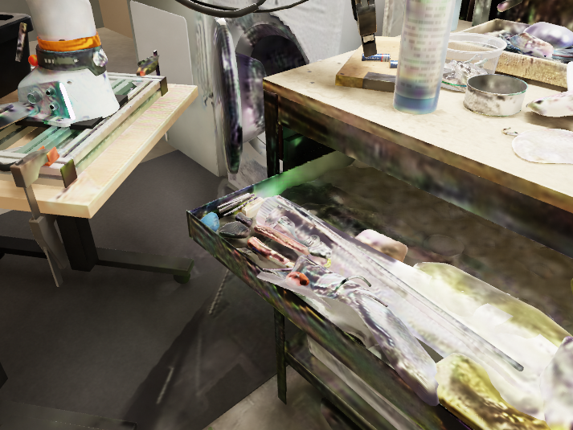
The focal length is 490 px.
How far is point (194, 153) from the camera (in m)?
2.517
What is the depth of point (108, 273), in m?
1.842
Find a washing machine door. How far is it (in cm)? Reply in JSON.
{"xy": [231, 116], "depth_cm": 152.1}
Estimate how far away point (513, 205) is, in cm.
61.9
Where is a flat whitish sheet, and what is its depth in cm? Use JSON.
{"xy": [544, 145], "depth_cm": 64.0}
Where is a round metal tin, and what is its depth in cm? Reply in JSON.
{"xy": [490, 97], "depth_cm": 71.8}
